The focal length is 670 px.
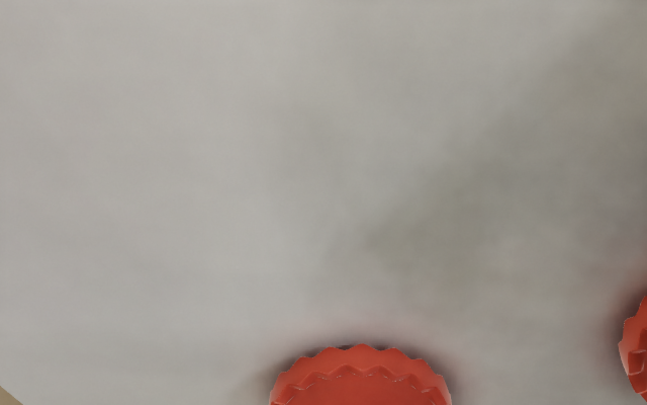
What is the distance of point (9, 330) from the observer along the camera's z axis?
111 millimetres

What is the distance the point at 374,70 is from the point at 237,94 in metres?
0.017

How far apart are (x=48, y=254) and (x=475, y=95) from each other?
0.066 metres

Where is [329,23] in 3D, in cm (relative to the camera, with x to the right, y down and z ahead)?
(0.1, -2.1, 7.7)

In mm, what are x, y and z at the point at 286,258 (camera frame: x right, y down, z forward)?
(-6, 8, 100)

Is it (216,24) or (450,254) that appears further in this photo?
(450,254)

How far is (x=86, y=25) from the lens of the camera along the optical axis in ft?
0.257

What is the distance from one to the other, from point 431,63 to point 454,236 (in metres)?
0.028

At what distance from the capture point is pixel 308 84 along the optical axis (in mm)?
82

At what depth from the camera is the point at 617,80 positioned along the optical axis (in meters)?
0.081

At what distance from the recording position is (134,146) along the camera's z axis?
8.8 centimetres

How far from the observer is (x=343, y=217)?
3.73 inches

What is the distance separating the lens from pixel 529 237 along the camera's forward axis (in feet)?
0.315

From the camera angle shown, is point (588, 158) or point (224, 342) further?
point (224, 342)

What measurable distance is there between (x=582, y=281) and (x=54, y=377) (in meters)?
0.091

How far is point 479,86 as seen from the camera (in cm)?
8.2

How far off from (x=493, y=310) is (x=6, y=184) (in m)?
0.074

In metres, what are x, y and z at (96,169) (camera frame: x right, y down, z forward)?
(-0.031, -0.004, 0.091)

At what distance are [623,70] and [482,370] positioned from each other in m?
0.057

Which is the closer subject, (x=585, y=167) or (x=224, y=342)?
(x=585, y=167)

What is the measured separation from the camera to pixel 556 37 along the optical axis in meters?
0.078
